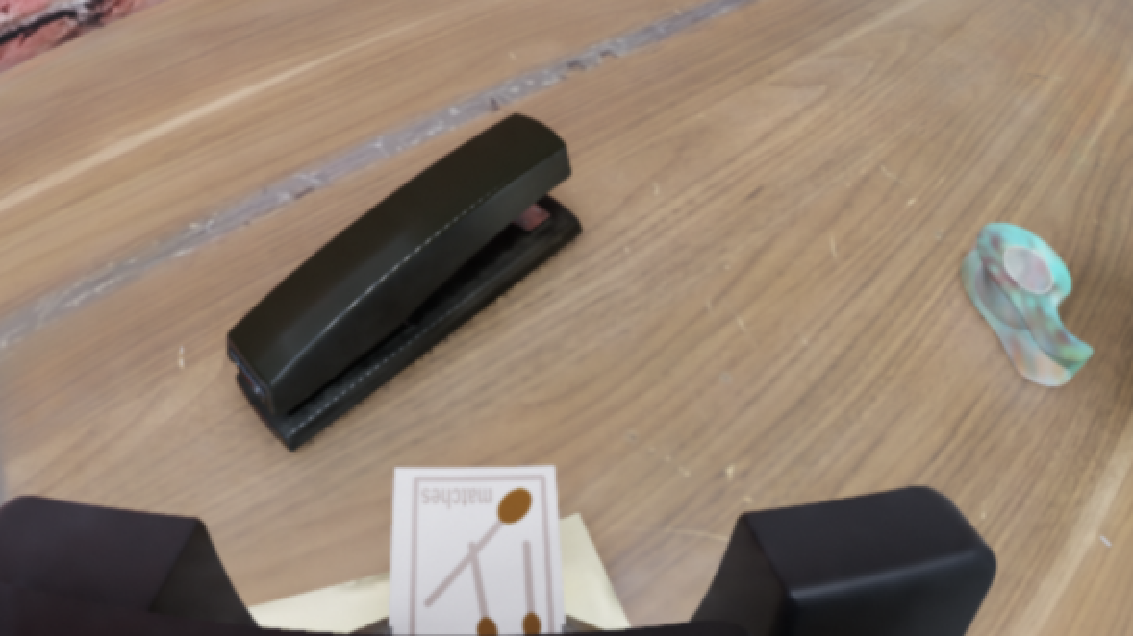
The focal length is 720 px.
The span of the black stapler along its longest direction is 149 mm.
